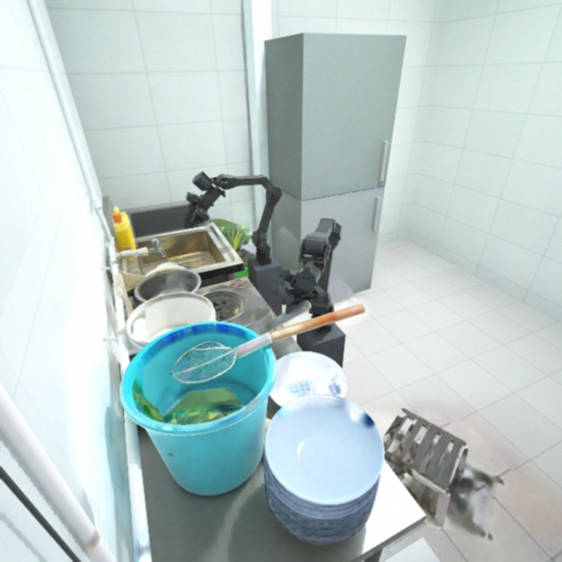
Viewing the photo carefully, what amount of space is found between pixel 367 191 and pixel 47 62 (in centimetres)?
190.6

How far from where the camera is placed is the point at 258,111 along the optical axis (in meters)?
2.351

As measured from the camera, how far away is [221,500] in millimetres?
800

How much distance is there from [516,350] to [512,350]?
1.13 inches

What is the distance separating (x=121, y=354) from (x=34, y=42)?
105.9cm

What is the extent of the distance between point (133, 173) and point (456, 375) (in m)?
2.500

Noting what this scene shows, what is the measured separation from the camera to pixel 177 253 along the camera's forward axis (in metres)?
2.068

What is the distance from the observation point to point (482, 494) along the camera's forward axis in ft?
4.940

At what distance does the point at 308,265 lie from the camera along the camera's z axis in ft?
3.030

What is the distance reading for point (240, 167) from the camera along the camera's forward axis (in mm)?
2634

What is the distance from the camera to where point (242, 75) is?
2.339 meters

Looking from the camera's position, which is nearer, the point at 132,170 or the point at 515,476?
the point at 515,476

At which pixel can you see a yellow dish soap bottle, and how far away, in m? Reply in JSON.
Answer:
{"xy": [120, 224], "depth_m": 1.685}

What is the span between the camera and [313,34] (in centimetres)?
178.2

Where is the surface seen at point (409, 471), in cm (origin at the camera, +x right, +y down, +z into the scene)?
(53.5, 79.0, 140.9)

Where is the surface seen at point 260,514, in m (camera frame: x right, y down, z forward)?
(-0.047, 0.532, 0.774)

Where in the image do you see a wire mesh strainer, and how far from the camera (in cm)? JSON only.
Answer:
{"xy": [278, 335], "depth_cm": 80.7}

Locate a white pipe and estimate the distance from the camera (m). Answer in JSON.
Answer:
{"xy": [21, 440], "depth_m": 0.321}

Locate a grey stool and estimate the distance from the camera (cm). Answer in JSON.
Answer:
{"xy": [462, 451], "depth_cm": 146.4}

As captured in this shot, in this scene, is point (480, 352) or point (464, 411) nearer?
point (464, 411)

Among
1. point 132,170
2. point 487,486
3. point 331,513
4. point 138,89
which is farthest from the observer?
point 132,170
